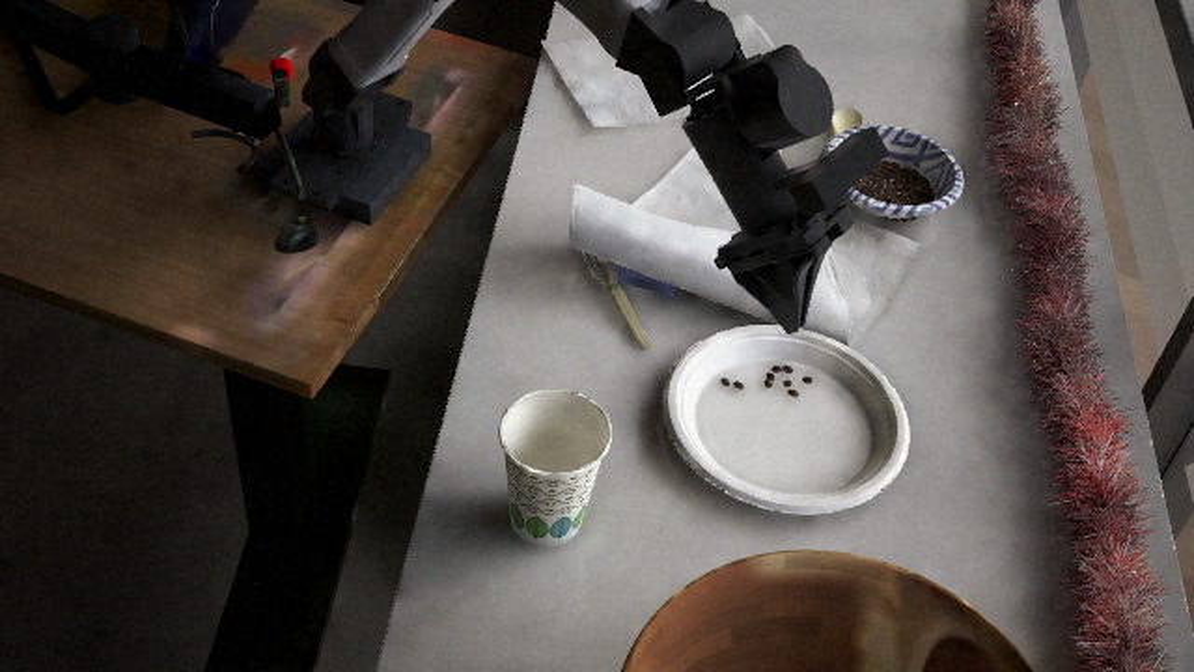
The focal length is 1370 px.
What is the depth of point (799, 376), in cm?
129.0
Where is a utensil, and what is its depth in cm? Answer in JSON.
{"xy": [605, 277], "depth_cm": 135.7}
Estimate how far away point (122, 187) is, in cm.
147.9
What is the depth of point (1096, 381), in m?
1.259
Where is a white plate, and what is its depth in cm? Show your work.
Pixel: (829, 452)
Edges: (662, 399), (910, 440)
Apparent size = √((910 - 662)² + (440 - 399)²) = 251 px
Physical size ≈ 22.4 cm
Depth = focal length × physical size / apparent size = 1370 × 22.4 / 251 = 122.3 cm
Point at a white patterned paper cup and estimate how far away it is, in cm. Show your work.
Pixel: (547, 450)
Edges: (517, 533), (570, 391)
Apparent size = √((570 - 517)² + (533 - 391)²) = 152 px
Physical size ≈ 12.9 cm
Depth = focal length × physical size / apparent size = 1370 × 12.9 / 152 = 116.3 cm
